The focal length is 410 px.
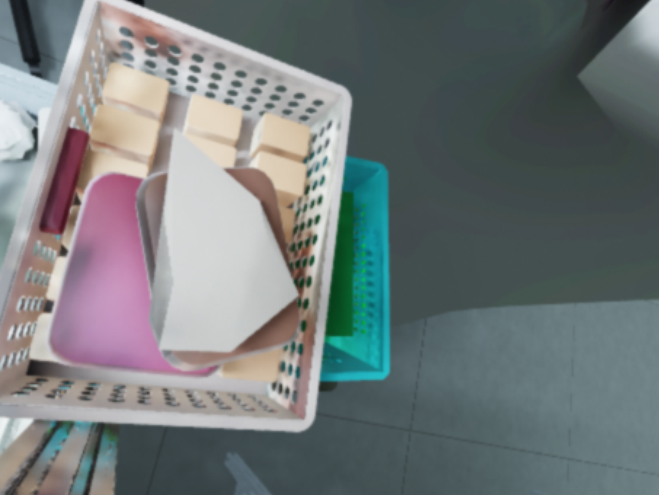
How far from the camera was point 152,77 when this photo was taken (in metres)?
0.32

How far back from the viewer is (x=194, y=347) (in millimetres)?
189

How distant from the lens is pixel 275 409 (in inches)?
11.88

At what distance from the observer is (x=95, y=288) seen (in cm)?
22.1

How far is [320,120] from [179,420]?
270 millimetres

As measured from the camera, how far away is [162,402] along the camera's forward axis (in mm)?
268

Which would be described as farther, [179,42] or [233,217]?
[179,42]

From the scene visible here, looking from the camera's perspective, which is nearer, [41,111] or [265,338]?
[265,338]

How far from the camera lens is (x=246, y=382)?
344 millimetres

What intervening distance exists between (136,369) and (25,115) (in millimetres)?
325

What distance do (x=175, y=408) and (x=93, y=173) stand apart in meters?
0.17

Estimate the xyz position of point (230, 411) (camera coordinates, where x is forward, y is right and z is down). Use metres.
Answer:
(0.276, -0.069, 0.110)

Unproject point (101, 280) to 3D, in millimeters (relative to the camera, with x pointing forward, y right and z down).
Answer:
(223, -128, 18)

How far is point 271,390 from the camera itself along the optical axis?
0.34 m

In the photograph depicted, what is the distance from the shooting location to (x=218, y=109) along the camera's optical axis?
0.34 meters

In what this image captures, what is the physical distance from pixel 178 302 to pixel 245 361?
0.13 metres

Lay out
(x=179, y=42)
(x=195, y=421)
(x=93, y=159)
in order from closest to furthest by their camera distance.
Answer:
1. (x=195, y=421)
2. (x=93, y=159)
3. (x=179, y=42)
